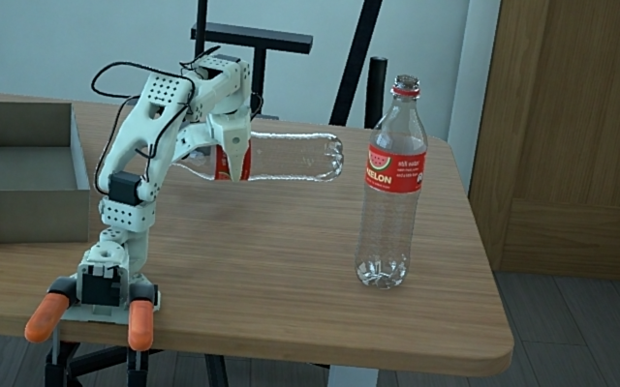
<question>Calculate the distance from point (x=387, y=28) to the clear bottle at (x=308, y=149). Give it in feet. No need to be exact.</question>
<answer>~5 feet.</answer>
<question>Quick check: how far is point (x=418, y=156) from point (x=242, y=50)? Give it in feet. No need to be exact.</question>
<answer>~6 feet.</answer>
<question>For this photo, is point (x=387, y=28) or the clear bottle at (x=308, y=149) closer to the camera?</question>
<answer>The clear bottle at (x=308, y=149).</answer>
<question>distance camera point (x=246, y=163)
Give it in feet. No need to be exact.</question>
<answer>~5 feet.</answer>
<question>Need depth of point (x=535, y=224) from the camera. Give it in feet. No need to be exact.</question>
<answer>~10 feet.</answer>
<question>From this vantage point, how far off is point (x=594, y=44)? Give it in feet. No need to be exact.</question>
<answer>~9 feet.</answer>
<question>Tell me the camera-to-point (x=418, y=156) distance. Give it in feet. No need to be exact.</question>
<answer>~4 feet.</answer>
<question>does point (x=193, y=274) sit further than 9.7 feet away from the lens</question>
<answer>No.</answer>
